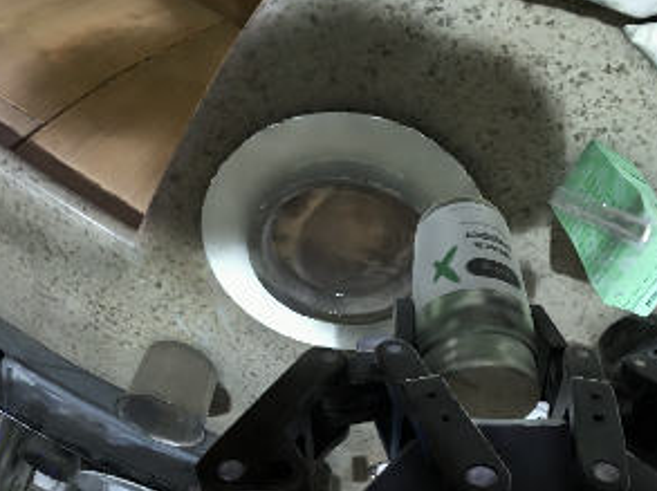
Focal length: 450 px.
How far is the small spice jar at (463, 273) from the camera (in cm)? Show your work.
Physical span ≈ 4.1 cm
Endpoints: (412, 275), (519, 271)
Span in pixels = √((519 − 412)² + (275 − 271)²) = 107 px
Distance = focal length × physical span ÷ span in pixels = 450 × 4.1 ÷ 107 = 17.2 cm
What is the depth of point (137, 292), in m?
0.395
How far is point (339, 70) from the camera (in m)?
0.251
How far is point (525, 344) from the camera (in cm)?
13.6
